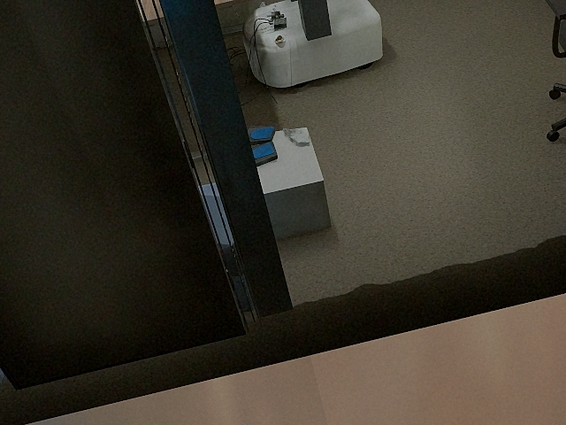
Can you tell how far the point at column 57, row 30 is from the camera?
201 cm
From this vantage point, how far off is the point at column 562, row 57?
327 cm
I'd like the distance from the camera to the point at column 350, row 113.
399 cm
Estimate how far from the lens the point at column 349, row 174 is.
359 cm
